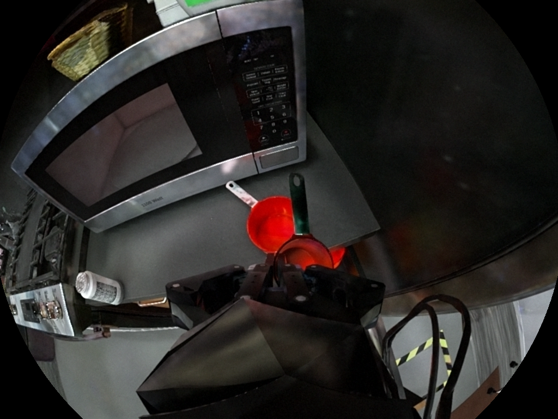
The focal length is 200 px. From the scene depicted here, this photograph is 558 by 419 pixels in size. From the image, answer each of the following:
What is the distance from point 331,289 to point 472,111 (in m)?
0.19

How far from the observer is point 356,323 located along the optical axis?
0.235 feet

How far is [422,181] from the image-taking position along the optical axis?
19.1 centimetres

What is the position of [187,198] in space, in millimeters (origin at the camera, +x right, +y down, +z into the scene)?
(-198, -24, 395)

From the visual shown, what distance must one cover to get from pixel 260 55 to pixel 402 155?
218 mm

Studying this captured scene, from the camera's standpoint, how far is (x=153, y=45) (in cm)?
13.1

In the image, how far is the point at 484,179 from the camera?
0.334 ft

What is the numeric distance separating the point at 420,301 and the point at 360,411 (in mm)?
130

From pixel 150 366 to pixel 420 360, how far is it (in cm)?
175.6

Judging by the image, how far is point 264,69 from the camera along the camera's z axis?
206 mm

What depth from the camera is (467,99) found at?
92 mm

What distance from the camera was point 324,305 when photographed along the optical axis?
0.09 metres

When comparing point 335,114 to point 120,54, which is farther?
point 335,114

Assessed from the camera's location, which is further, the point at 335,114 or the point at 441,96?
the point at 335,114

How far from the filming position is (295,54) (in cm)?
19.5

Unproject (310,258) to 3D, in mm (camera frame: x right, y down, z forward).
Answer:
(35, 54, 209)

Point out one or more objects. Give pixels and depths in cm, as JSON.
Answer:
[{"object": "white bottle", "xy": [96, 288], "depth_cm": 22.7}, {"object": "stove grate", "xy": [64, 232], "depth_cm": 28.8}]

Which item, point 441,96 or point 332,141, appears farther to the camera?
point 332,141
